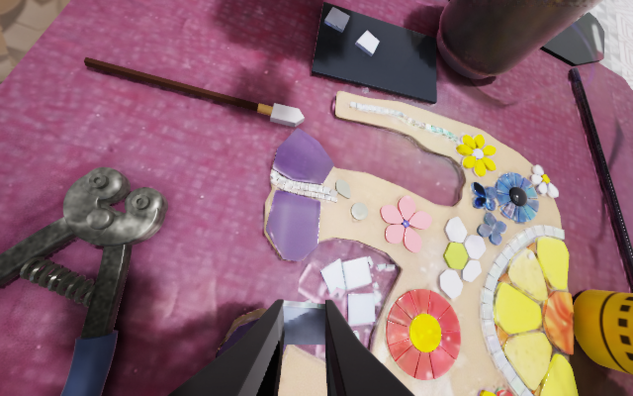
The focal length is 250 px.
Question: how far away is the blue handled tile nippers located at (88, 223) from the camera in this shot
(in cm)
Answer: roughly 14.2cm

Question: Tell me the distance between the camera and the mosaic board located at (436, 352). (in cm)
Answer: roughly 17.8cm

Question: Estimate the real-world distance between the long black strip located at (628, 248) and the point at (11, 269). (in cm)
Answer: roughly 48.2cm

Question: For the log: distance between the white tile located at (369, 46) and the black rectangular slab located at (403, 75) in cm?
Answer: roughly 4.1cm

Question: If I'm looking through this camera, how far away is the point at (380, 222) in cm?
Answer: roughly 19.6cm

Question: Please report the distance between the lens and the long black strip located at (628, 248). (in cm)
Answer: roughly 24.2cm

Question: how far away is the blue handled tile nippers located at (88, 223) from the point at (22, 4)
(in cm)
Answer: roughly 151.6cm

